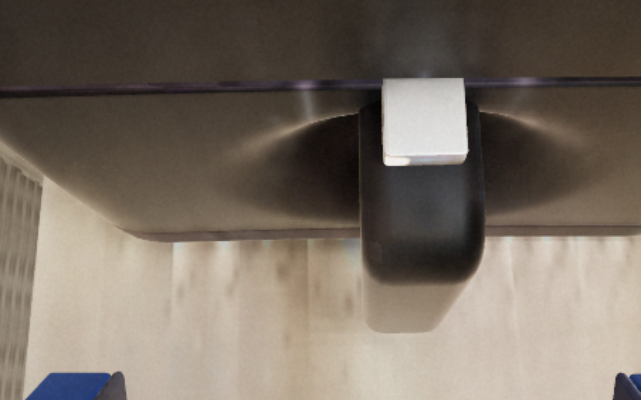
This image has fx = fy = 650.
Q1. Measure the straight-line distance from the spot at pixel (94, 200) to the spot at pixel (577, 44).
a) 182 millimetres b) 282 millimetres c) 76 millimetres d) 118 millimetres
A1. a

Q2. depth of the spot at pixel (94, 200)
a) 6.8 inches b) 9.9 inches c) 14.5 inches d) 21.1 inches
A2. b

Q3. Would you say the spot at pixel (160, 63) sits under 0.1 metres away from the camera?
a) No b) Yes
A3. a

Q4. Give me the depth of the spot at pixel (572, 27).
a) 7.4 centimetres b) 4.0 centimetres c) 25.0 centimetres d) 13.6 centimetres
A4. d

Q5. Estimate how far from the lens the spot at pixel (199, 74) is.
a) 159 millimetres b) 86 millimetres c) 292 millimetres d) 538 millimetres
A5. a

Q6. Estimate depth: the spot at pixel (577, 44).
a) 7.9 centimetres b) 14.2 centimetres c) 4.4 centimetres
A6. b

